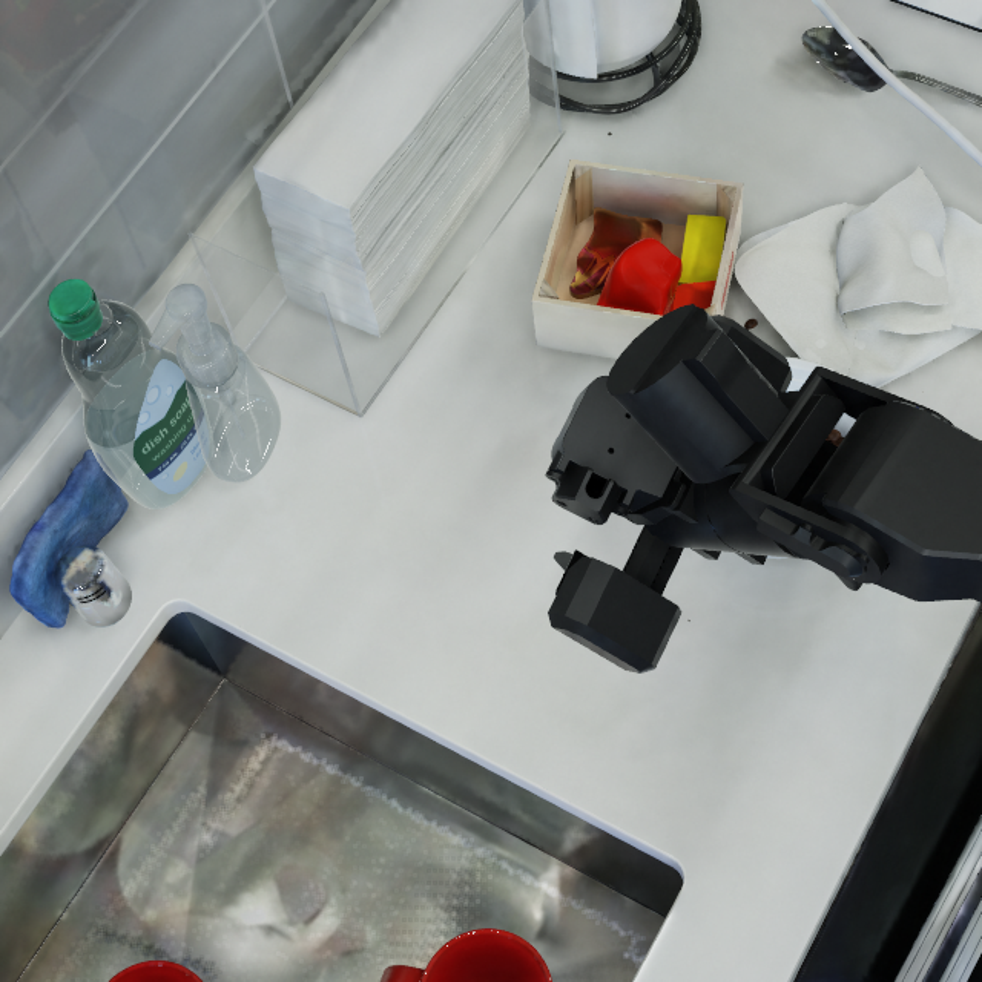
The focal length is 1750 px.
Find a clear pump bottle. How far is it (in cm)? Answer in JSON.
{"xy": [240, 408], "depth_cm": 121.4}
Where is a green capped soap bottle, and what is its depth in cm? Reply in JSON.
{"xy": [115, 393], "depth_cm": 114.4}
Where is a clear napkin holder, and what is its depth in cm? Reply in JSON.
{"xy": [330, 350], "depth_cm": 123.2}
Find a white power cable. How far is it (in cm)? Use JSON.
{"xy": [849, 34], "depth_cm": 130.2}
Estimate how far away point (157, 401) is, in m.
1.181
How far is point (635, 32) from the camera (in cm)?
135.9
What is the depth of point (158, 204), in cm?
121.1
